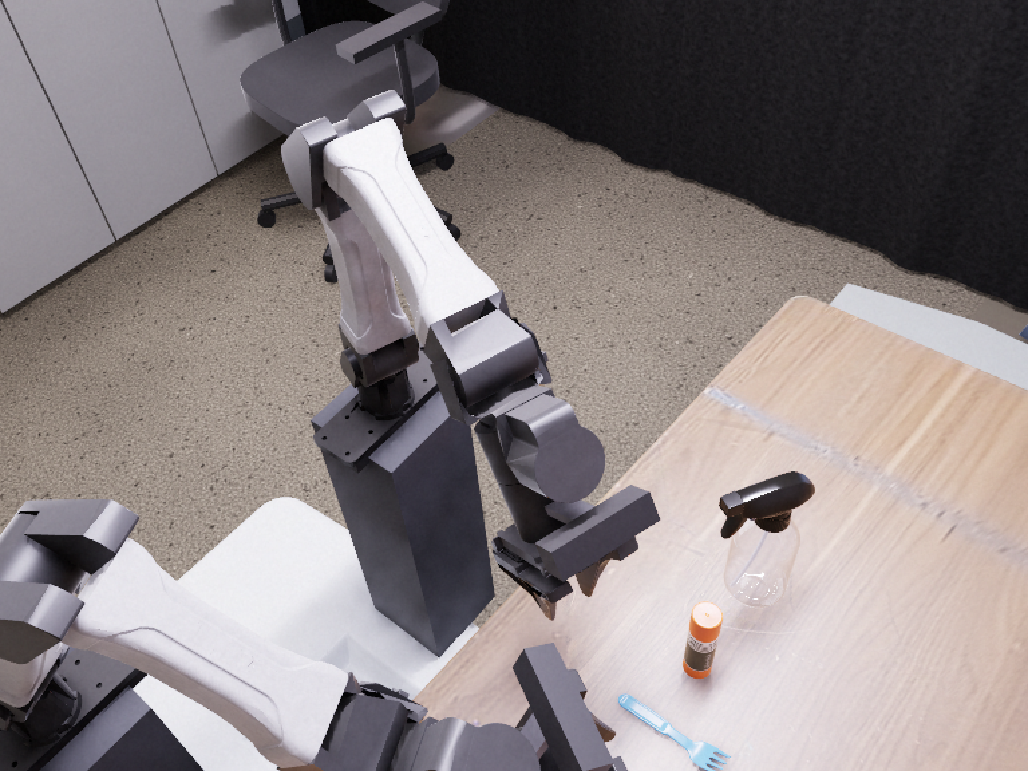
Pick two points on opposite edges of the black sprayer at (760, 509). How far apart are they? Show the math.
Actual size ≈ 8.0 cm
Opposite edges: (725, 521), (814, 491)
Apparent size = √((814 − 725)² + (521 − 491)²) = 94 px
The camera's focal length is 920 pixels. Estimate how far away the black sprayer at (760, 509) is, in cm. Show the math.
Distance = focal length × actual size / apparent size = 920 × 8.0 / 94 = 78.3 cm
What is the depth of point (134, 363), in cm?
252.2
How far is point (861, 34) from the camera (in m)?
2.10
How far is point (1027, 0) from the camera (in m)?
1.82
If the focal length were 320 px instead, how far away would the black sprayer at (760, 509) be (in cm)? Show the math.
Distance = focal length × actual size / apparent size = 320 × 8.0 / 94 = 27.2 cm
